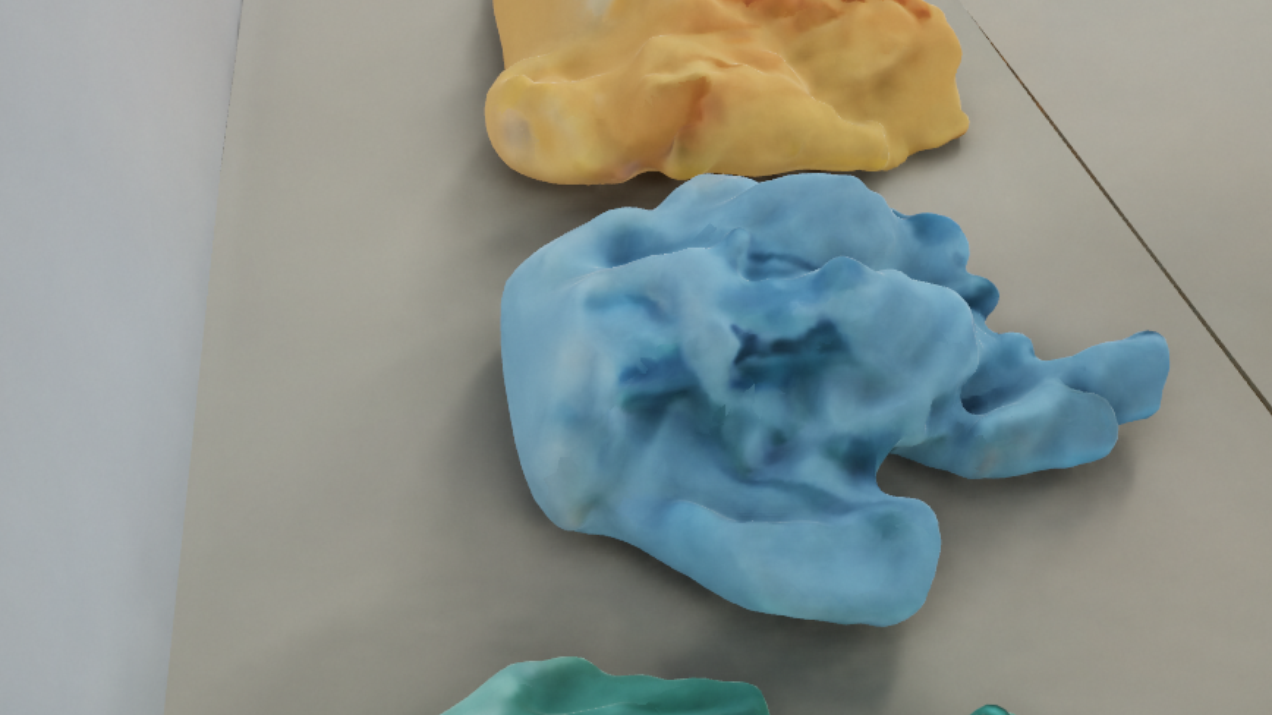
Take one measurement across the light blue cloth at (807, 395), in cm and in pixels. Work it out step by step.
Actual span ≈ 19.9 cm
Edges: (516, 268), (995, 477)
Span in the image = √((995 - 516)² + (477 - 268)²) = 523 px
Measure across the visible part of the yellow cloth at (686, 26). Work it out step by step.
Actual span ≈ 23.7 cm
Edges: (499, 36), (943, 14)
Span in the image = √((943 - 499)² + (36 - 14)²) = 445 px
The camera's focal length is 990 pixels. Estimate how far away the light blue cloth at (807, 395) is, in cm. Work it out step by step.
Distance = focal length · actual span / span in the image = 990 · 19.9 / 523 = 37.7 cm
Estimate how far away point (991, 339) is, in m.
0.392
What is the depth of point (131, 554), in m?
0.332
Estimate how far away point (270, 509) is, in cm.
38.2
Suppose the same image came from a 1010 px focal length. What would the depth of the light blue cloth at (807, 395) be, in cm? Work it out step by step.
Distance = focal length · actual span / span in the image = 1010 · 19.9 / 523 = 38.4 cm
